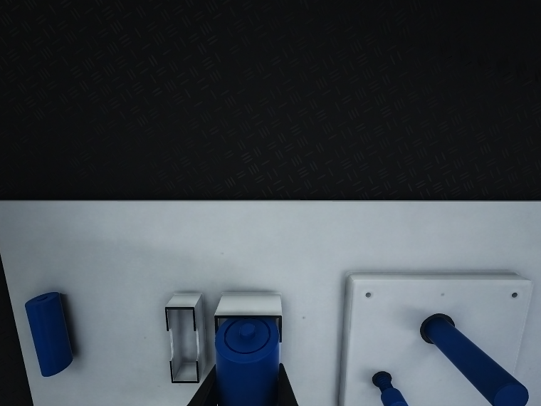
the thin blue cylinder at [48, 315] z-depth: 5 in.
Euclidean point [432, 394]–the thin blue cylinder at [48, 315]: 10 in.
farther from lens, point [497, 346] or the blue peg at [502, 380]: Point [497, 346].
